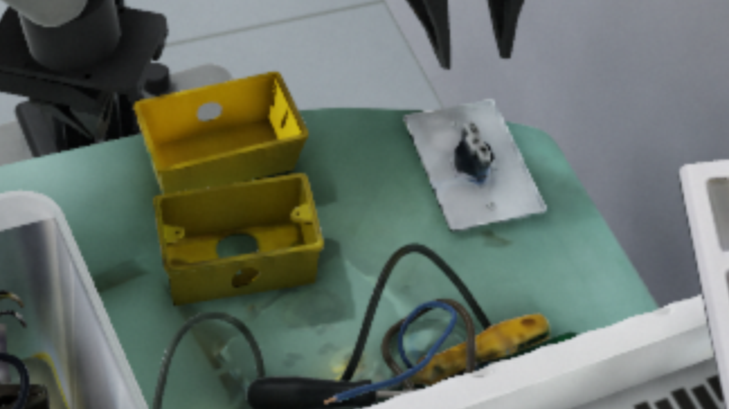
What's the minimum gripper opening that fits around the open yellow electrical box at column 284, row 264 (millimetres)? Reply in plain English.
=> Width-wise, the open yellow electrical box at column 284, row 264 comes in at 106 millimeters.
Q: distance between the yellow wall box at column 250, row 133 and the yellow handled screwdriver at column 493, row 338 (millimetres)? Reply in plain English.
=> Going straight from the yellow wall box at column 250, row 133 to the yellow handled screwdriver at column 493, row 338 covers 258 millimeters.
